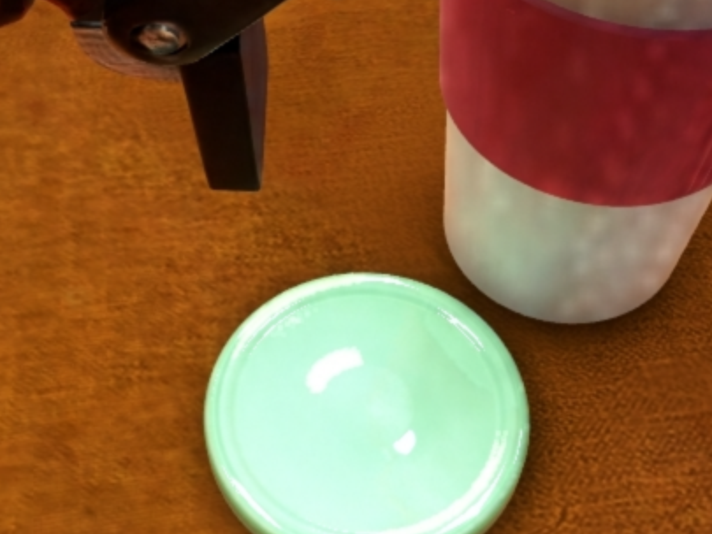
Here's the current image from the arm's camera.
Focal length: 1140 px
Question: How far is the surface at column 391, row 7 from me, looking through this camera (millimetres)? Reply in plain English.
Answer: The surface at column 391, row 7 is at a depth of 393 mm.

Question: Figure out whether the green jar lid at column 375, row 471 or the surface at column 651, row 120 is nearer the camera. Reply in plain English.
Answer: Weighing the surface at column 651, row 120 against the green jar lid at column 375, row 471 for camera distance, the nearer is the surface at column 651, row 120.

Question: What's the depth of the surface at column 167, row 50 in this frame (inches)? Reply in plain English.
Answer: Relative to the camera, the surface at column 167, row 50 sits at a depth of 4.5 in.

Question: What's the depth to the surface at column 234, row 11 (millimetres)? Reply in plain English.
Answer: The surface at column 234, row 11 has a depth from the camera of 110 mm.

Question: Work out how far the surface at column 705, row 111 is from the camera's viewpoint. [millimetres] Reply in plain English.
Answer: The surface at column 705, row 111 lies at roughly 239 mm from the camera.

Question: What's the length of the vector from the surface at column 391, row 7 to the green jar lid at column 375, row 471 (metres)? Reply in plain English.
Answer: The estimated distance from the green jar lid at column 375, row 471 to the surface at column 391, row 7 is 0.176 m.

